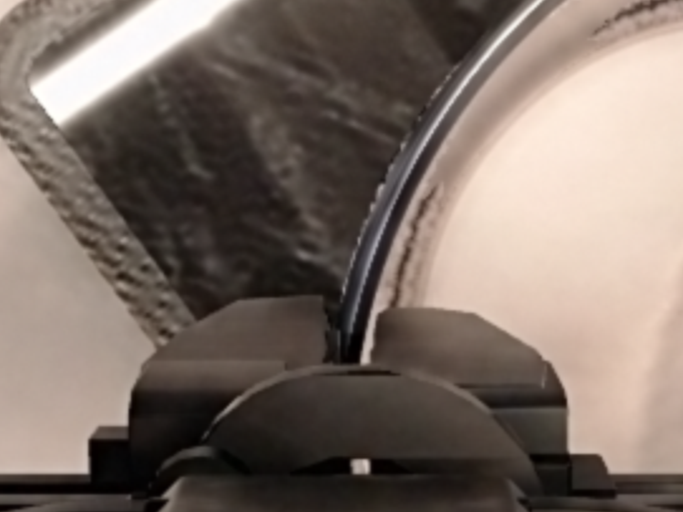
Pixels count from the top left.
The estimated depth of the spot at pixel (575, 291) from the camera is 233mm.
The depth of the spot at pixel (376, 450) is 145mm.
The camera sees the spot at pixel (520, 374) at a depth of 158mm.
The spot at pixel (520, 364) and the spot at pixel (613, 155) differ in depth, and the closer of them is the spot at pixel (520, 364).
The spot at pixel (1, 238) is at a depth of 297mm.
The spot at pixel (275, 56) has a depth from the camera of 294mm.
The distance separating the spot at pixel (575, 291) and the spot at pixel (1, 238) is roughly 103mm.
